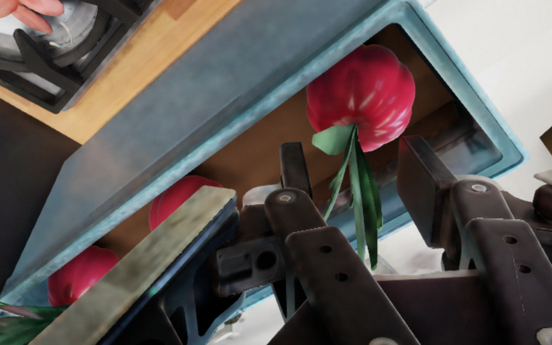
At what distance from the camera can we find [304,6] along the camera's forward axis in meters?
0.204

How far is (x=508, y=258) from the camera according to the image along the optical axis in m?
0.092

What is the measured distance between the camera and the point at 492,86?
1.157 m

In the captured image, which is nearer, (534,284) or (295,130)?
(534,284)

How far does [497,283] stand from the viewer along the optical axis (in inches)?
3.40

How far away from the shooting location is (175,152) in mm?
206

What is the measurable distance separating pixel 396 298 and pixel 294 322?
2.0cm

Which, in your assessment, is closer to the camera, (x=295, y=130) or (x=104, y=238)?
(x=295, y=130)

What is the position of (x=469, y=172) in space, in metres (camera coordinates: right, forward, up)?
(0.082, 0.211, 0.000)

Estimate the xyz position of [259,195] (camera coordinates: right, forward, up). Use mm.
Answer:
(-5, 138, -6)

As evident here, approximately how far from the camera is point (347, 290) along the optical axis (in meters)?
0.085

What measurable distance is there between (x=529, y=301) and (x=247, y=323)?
75.47 inches

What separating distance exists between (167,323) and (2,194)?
0.279 meters

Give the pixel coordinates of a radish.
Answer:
(367, 113)

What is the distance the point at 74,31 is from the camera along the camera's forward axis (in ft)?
0.999

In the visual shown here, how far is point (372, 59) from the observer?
0.570 ft

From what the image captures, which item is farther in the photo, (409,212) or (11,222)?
(11,222)

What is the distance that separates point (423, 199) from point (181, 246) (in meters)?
0.078
